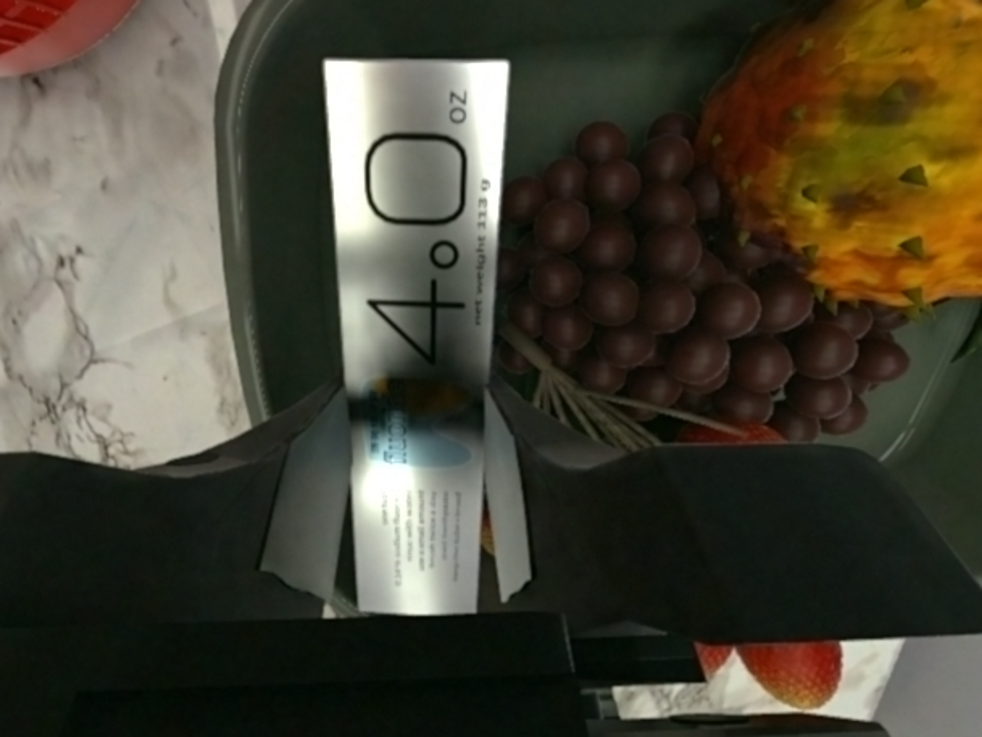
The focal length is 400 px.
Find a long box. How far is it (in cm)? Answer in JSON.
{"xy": [413, 474], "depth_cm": 13.5}
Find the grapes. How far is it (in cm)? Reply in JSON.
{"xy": [681, 287], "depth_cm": 13.1}
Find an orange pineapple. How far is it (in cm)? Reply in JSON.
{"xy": [898, 124], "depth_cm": 9.5}
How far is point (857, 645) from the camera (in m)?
0.289
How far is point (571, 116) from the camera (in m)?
0.169
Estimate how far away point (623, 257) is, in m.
0.141
